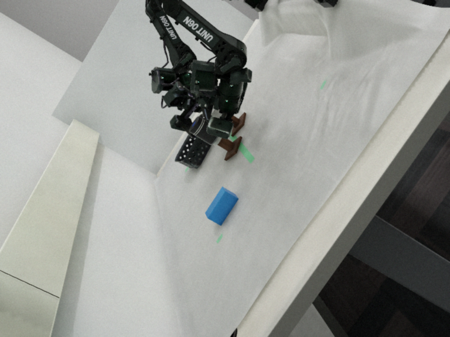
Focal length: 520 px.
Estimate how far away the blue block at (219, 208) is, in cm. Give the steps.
Physical span ~ 8.4 cm
Opposite edges: (212, 220), (231, 191)
Apparent span = sqrt((231 - 212)**2 + (220 - 191)**2) = 35 px
Distance = focal length * physical span / apparent span = 520 * 8.4 / 35 = 124.8 cm
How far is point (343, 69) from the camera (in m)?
1.134
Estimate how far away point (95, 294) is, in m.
1.053
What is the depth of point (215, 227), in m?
1.309
